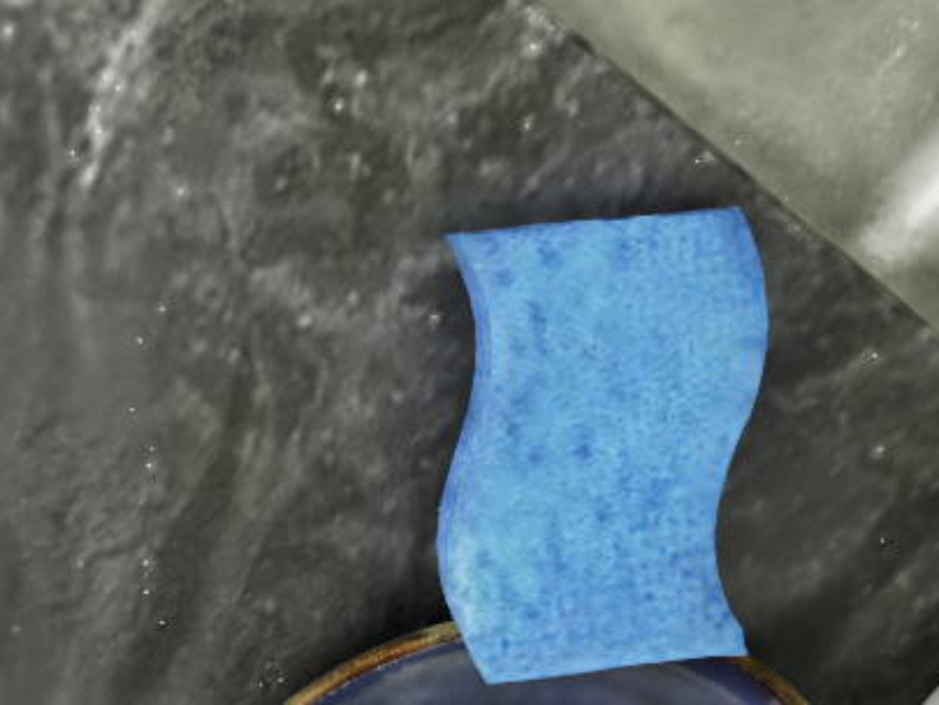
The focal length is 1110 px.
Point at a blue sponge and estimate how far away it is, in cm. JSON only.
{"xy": [566, 488], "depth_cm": 27.2}
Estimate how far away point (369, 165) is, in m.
0.27
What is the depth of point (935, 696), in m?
0.33
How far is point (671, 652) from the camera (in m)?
0.28
